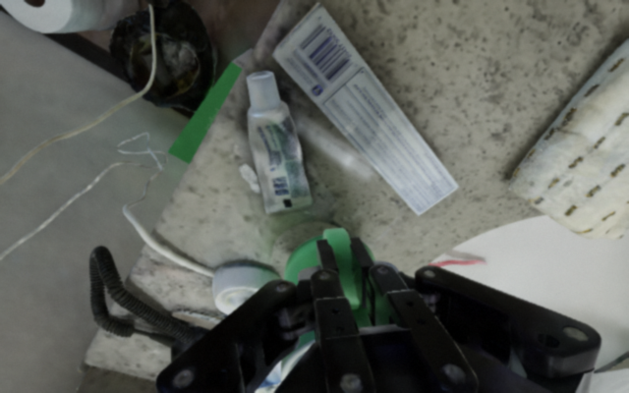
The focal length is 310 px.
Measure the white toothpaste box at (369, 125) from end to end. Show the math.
Real size: about 14.1 cm
Edges: (294, 27), (431, 206)
Size in the image = sqrt((431 - 294)^2 + (206 - 27)^2) = 225 px
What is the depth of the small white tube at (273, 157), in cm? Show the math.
Real size: about 3.3 cm
Edges: (254, 162), (301, 151)
Size in the image = sqrt((301 - 254)^2 + (162 - 151)^2) = 48 px
Distance from the camera = focal length * real size / size in the image = 310 * 3.3 / 48 = 21.3 cm
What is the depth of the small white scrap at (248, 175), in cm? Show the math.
Real size: about 2.5 cm
Edges: (242, 165), (260, 192)
Size in the image = sqrt((260 - 242)^2 + (192 - 165)^2) = 32 px
Distance from the camera = focal length * real size / size in the image = 310 * 2.5 / 32 = 24.2 cm
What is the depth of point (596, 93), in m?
0.196
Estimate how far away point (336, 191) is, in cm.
23.7
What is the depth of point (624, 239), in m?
0.401
